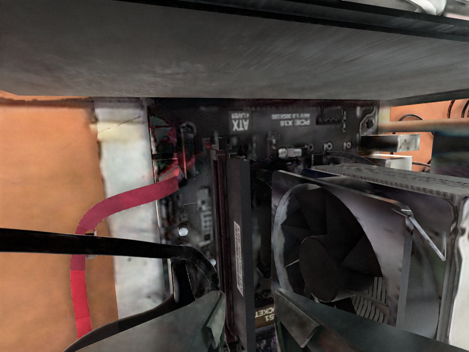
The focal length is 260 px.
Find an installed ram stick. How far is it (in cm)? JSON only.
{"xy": [243, 281], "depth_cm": 16.4}
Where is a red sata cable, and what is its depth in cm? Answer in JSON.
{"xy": [151, 195], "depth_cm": 13.1}
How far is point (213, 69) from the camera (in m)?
0.088
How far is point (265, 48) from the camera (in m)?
0.067
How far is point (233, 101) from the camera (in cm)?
17.9
